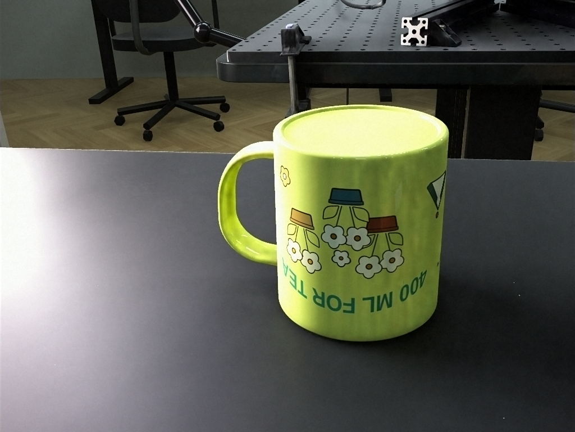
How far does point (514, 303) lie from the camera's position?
312 millimetres

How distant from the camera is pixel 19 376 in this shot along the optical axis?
0.275 m

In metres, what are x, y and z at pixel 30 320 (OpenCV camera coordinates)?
(-0.137, 0.056, 0.315)

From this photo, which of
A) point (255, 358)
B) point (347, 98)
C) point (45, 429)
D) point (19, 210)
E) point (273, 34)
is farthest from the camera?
point (347, 98)

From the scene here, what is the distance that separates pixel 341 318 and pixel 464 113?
139.1 centimetres

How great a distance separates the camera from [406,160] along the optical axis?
250mm

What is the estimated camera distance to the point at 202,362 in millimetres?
279

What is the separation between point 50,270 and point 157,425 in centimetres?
16.0

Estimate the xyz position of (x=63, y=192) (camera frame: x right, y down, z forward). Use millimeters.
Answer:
(-181, -19, 476)

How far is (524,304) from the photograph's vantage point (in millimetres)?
312

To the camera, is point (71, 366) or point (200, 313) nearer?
point (71, 366)

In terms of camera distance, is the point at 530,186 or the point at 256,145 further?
the point at 530,186

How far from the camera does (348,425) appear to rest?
0.240 meters

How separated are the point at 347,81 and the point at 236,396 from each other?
0.480 m

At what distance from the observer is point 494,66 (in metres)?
0.632

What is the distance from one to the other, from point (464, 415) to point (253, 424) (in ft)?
0.285

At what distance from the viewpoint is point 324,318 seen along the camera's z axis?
11.27 inches
